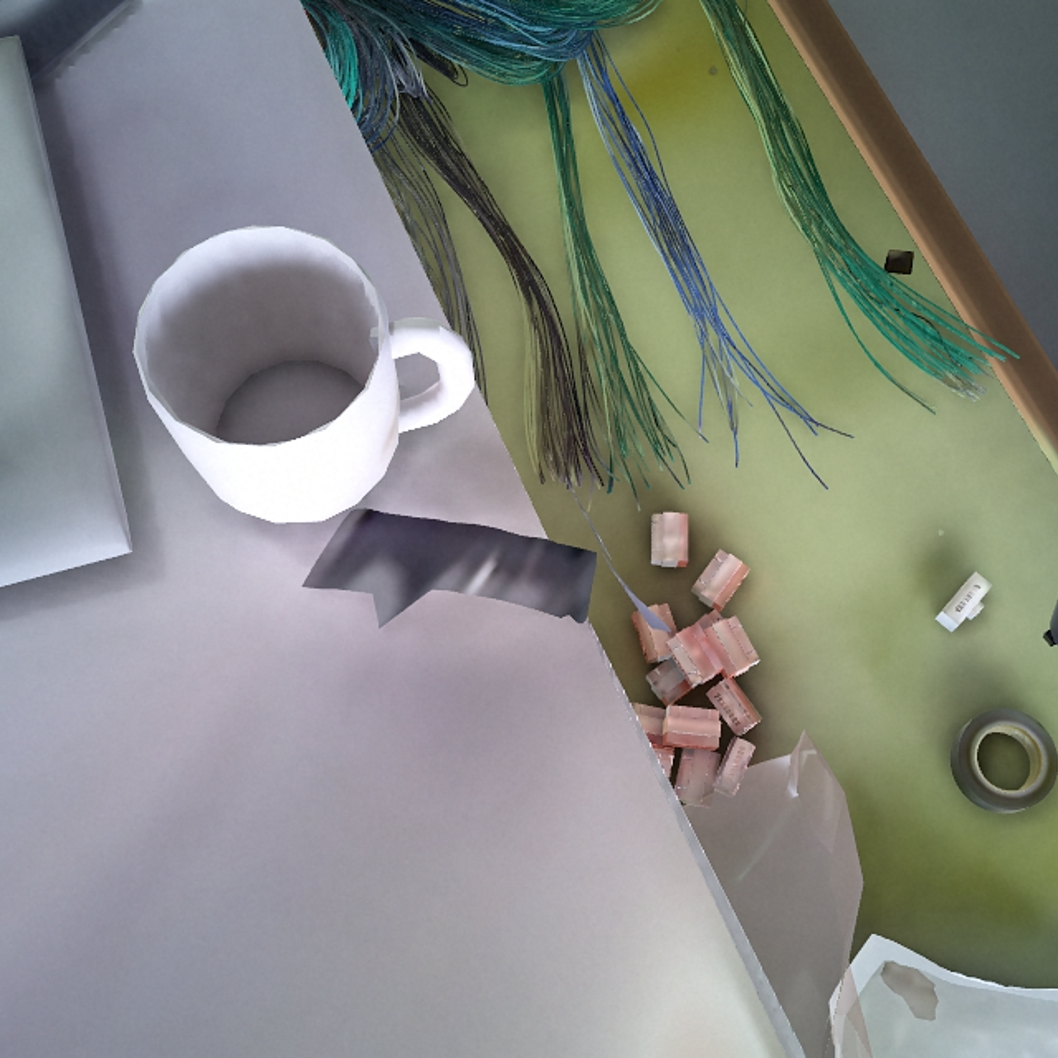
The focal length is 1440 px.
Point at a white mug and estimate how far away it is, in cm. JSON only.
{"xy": [290, 367], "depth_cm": 51.0}
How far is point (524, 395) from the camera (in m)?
0.901
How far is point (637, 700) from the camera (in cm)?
84.9
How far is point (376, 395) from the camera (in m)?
0.431
